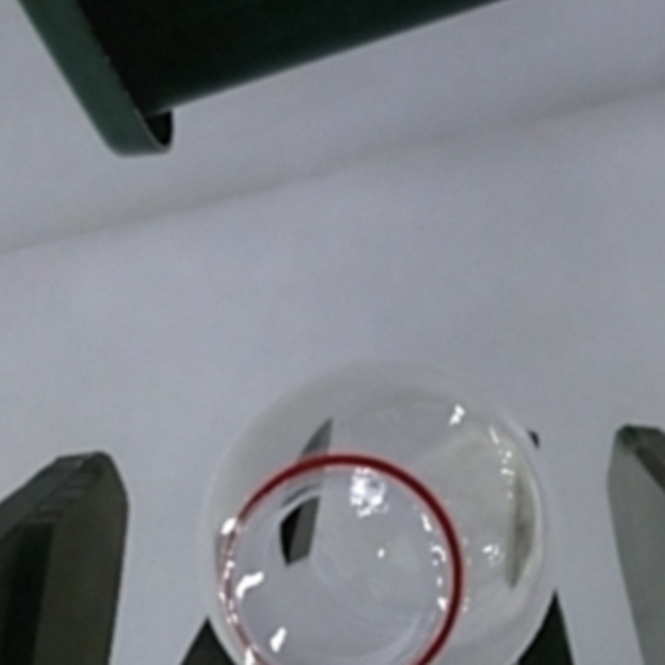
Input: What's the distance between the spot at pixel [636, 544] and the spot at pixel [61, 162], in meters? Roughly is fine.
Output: 0.80 meters
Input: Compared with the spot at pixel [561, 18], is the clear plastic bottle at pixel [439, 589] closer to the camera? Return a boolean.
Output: true
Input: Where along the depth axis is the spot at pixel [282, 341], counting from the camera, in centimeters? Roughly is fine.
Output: 89 centimeters
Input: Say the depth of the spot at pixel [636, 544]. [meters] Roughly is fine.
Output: 0.13 meters
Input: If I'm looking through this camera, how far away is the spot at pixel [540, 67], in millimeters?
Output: 860 millimeters
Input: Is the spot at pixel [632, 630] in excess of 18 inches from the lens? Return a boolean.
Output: true
